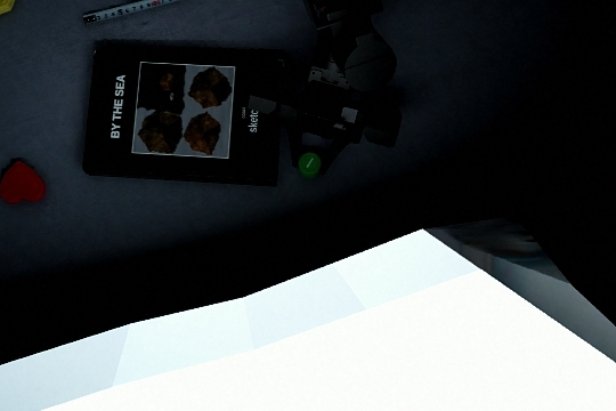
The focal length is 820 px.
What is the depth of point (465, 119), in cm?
106.3
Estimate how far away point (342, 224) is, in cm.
104.2
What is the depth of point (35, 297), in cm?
104.1
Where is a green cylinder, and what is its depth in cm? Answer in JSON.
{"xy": [307, 171], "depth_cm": 103.0}
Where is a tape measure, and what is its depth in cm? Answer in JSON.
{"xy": [148, 2], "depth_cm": 111.6}
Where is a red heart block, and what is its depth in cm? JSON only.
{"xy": [31, 188], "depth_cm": 105.6}
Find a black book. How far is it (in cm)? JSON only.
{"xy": [205, 121], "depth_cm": 104.5}
